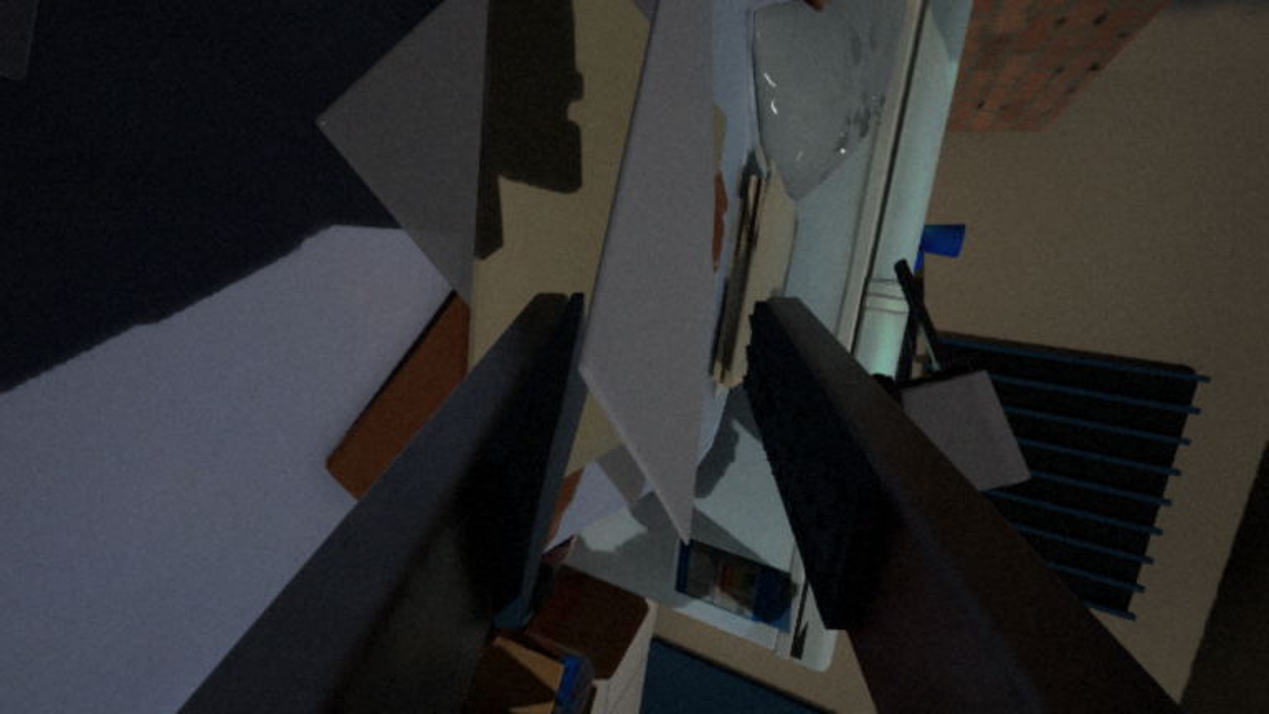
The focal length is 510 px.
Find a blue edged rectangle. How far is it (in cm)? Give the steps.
Pixel: (757, 594)
Endpoints: (679, 564), (791, 603)
Span in the image = sqrt((791 - 679)**2 + (603 - 564)**2) = 119 px
Real span ~ 16.8 cm
Depth = focal length * real span / span in the image = 510 * 16.8 / 119 = 72.0 cm
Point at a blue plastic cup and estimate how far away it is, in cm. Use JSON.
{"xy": [941, 242], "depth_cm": 80.9}
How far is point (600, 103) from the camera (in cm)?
17.7
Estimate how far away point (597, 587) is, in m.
1.690
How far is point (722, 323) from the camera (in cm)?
41.3
